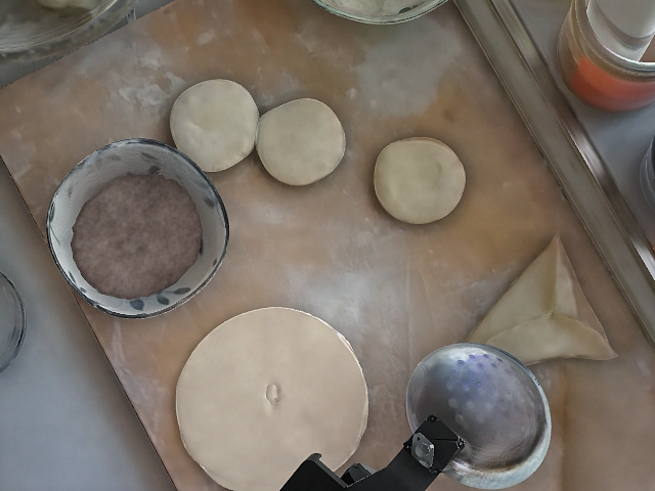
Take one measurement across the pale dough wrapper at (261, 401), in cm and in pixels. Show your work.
True span ≈ 12.4 cm
Edges: (180, 430), (360, 367)
Span in the image = √((360 − 180)² + (430 − 367)²) = 191 px
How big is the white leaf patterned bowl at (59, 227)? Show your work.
True span ≈ 11.3 cm
Edges: (79, 162), (194, 295)
Span in the image = √((194 − 79)² + (295 − 162)²) = 176 px
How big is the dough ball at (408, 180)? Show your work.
True span ≈ 6.1 cm
Edges: (373, 180), (465, 180)
Span in the image = 465 − 373 = 92 px
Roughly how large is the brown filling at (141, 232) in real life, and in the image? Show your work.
True span ≈ 8.7 cm
Edges: (77, 268), (195, 204)
Span in the image = √((195 − 77)² + (268 − 204)²) = 134 px
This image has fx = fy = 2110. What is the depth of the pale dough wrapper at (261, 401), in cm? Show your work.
Distance = focal length × true span / span in the image = 2110 × 12.4 / 191 = 137.0 cm
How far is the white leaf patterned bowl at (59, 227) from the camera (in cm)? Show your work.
Distance = focal length × true span / span in the image = 2110 × 11.3 / 176 = 135.5 cm
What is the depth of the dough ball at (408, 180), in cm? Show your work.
Distance = focal length × true span / span in the image = 2110 × 6.1 / 92 = 139.9 cm
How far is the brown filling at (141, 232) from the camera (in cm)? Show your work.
Distance = focal length × true span / span in the image = 2110 × 8.7 / 134 = 137.0 cm
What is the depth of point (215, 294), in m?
1.391
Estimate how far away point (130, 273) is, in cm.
137.5
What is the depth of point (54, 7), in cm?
142.3
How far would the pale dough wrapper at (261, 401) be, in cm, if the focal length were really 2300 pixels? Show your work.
Distance = focal length × true span / span in the image = 2300 × 12.4 / 191 = 149.3 cm
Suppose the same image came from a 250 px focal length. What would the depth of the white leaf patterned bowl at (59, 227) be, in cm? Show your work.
Distance = focal length × true span / span in the image = 250 × 11.3 / 176 = 16.1 cm
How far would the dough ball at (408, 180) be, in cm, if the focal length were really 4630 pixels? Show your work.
Distance = focal length × true span / span in the image = 4630 × 6.1 / 92 = 307.0 cm
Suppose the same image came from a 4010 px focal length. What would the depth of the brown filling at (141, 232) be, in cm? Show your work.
Distance = focal length × true span / span in the image = 4010 × 8.7 / 134 = 260.4 cm
